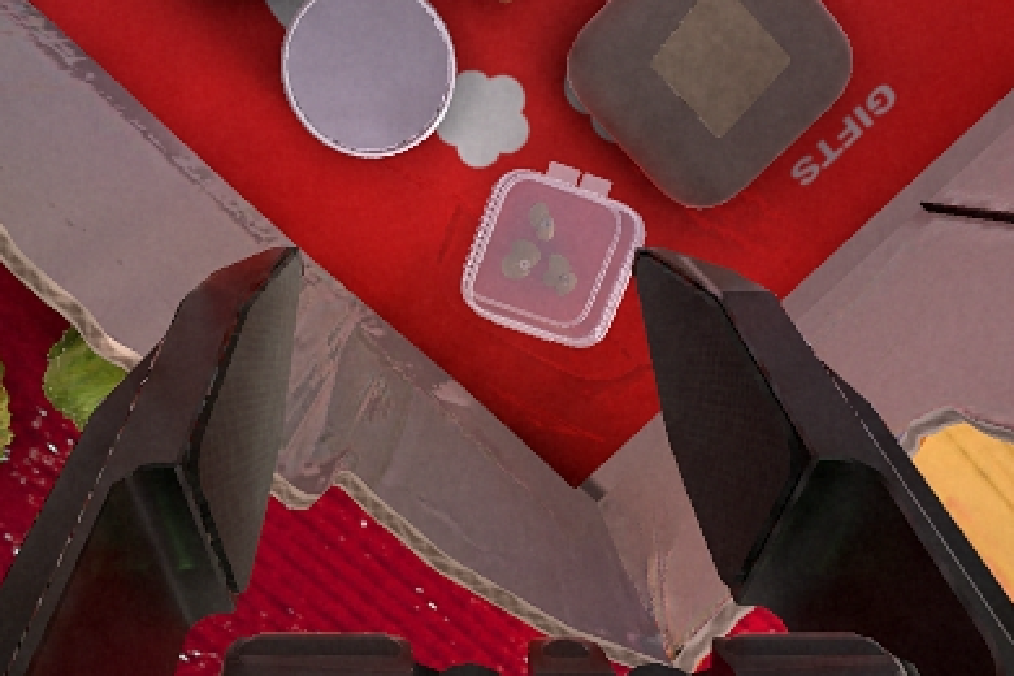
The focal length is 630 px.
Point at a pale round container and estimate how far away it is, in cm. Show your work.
Pixel: (396, 92)
Opposite edges: (281, 67), (454, 67)
Apparent size = 454 - 281 = 173 px
True size ≈ 3.7 cm
Depth = focal length · true size / apparent size = 630 · 3.7 / 173 = 13.5 cm
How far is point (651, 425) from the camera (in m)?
0.174
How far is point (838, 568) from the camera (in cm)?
6.5
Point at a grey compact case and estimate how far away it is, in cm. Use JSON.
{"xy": [713, 100], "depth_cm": 13.5}
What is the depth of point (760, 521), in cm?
6.8
